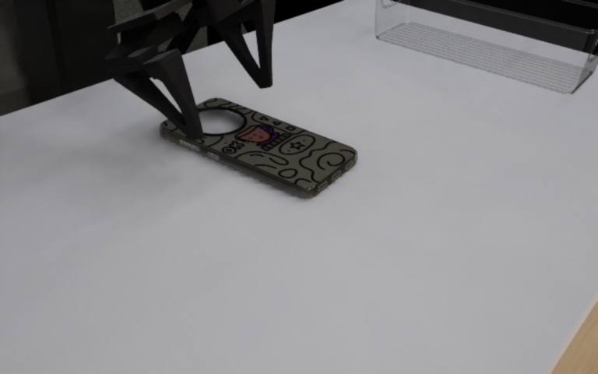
1. Need to know if the rounded rectangular slab @ (290, 172) is further from the camera than the point at (340, 265).
yep
2. depth of the point at (250, 65)
Answer in a sentence.
It's about 21.4 inches away.
3. Estimate the camera's range to the point at (350, 289). Tell me briefly.
About 15.7 inches from the camera.
4. Compute the depth difference, the point at (196, 121) minus the point at (464, 286). Answer in a sentence.
It's 2.7 inches deeper.
5. How far away does the point at (334, 261) sit from the point where this was shot? Tell me briefly.
About 16.6 inches.
